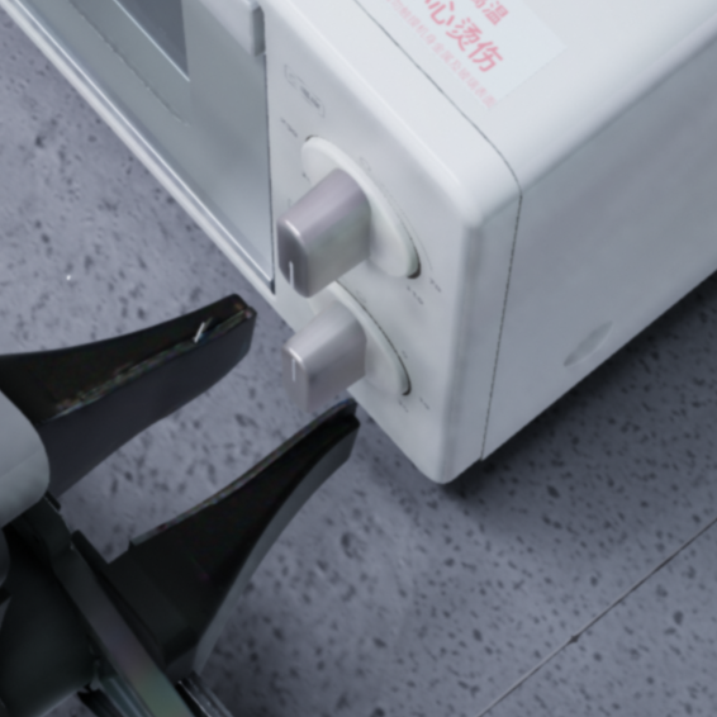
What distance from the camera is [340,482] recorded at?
0.789 meters

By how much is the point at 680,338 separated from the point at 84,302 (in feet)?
0.510

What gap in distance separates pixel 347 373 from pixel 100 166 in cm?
13.2

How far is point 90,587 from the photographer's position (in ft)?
2.165

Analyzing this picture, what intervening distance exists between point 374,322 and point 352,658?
0.356ft

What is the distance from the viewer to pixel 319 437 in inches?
27.45

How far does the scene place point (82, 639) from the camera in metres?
0.666

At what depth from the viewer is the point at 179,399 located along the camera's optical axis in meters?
0.723

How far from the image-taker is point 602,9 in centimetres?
60.8

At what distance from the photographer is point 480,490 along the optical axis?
788 mm

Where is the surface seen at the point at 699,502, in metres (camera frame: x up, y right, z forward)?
(-0.037, 0.087, 0.788)

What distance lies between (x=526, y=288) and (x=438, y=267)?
33 mm

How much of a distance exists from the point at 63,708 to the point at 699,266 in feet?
0.629

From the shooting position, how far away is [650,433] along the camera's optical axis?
0.794 meters

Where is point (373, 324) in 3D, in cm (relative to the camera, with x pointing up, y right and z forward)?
(0.8, 0.3, 70.3)

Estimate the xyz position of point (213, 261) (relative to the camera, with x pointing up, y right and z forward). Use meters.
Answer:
(0.025, -0.038, 0.809)

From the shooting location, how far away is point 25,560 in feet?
2.160

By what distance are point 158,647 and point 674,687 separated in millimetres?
168
